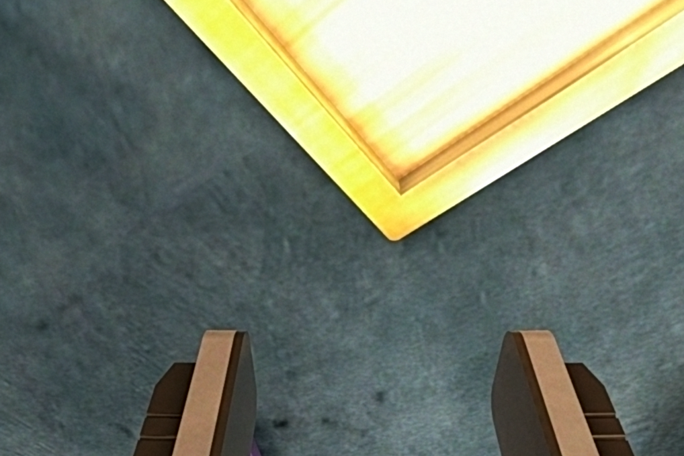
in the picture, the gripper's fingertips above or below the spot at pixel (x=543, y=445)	above
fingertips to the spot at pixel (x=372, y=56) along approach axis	1.8 in
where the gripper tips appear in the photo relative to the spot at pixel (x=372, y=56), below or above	below
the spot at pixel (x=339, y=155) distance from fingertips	1.8 in
